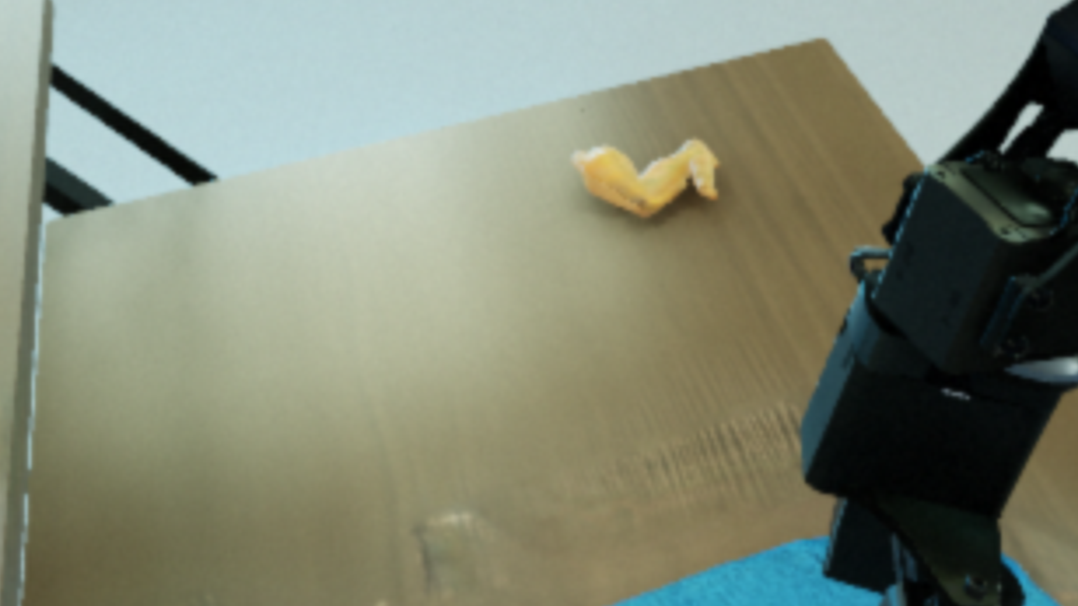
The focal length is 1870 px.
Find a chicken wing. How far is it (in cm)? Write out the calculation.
Position in the image: (628, 190)
Opposite edges: (584, 185), (713, 175)
Size in pixels = √((713 − 584)² + (185 − 175)²) = 129 px
Real size ≈ 6.2 cm
Distance = focal length × real size ÷ size in pixels = 1870 × 6.2 ÷ 129 = 89.9 cm
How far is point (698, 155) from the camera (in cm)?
89.6
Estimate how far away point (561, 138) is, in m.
0.964
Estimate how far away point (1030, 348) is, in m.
0.395
